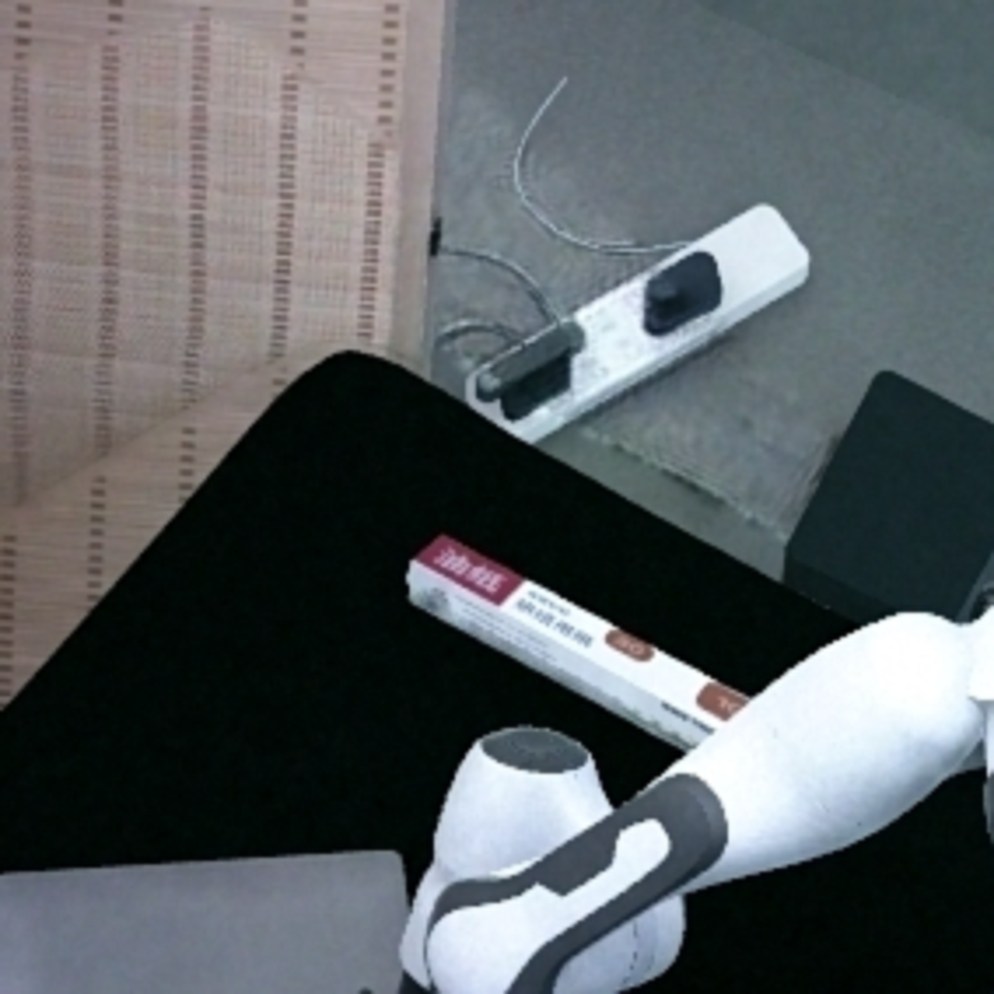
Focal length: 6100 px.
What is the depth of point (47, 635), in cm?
493.3
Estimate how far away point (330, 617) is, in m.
4.472
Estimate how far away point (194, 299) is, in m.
4.606
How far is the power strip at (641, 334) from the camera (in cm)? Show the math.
True size ≈ 8.6 cm
Edge pixels: (615, 290), (660, 366)
Size in the image = √((660 - 615)² + (366 - 290)²) = 88 px
Distance from the camera = focal length · true size / size in the image = 6100 · 8.6 / 88 = 596.1 cm
